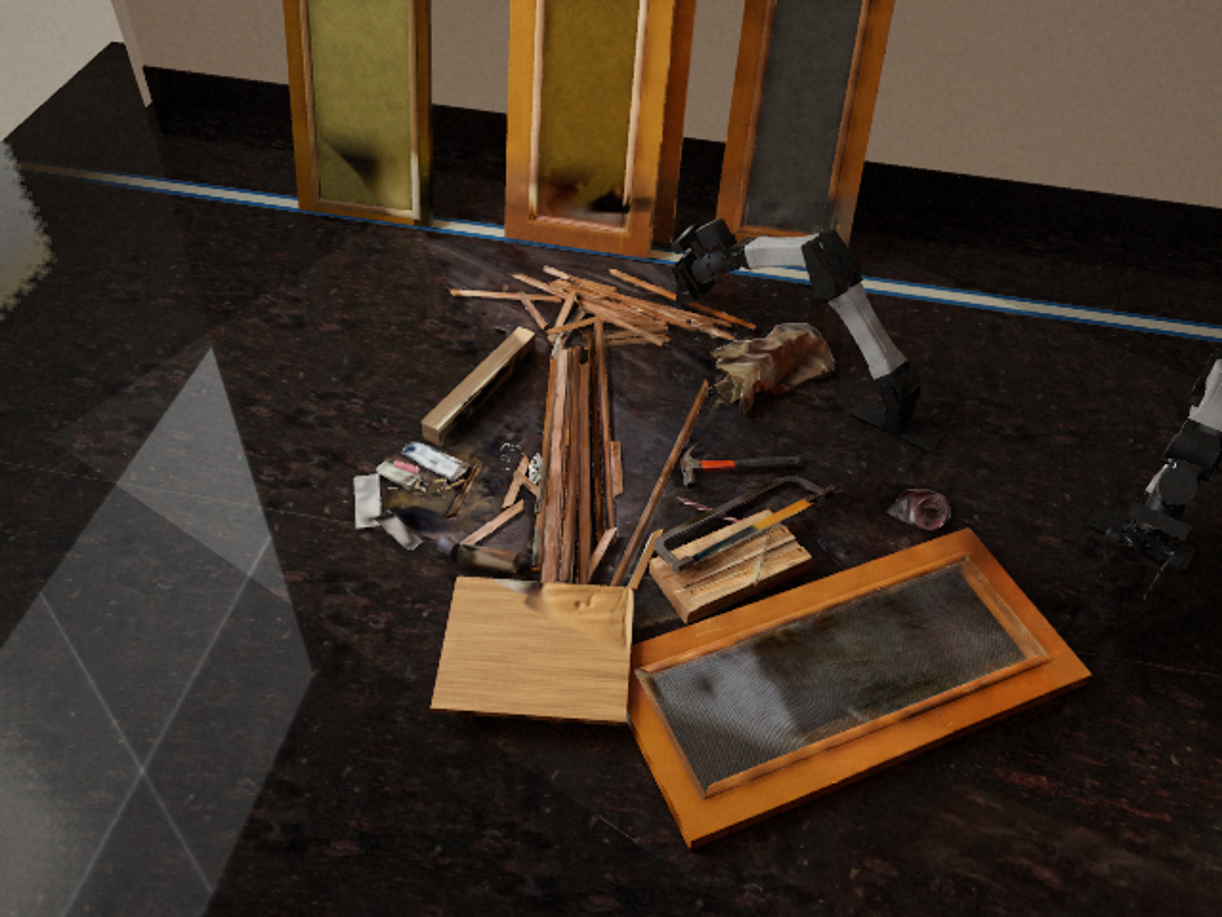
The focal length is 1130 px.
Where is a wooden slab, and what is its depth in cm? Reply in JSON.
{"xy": [489, 627], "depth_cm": 201.6}
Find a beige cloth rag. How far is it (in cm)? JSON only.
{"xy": [800, 360], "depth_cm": 257.3}
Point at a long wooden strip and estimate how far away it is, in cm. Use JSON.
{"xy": [552, 518], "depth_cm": 223.0}
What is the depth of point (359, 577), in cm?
215.7
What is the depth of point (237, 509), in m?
2.268
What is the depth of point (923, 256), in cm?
290.4
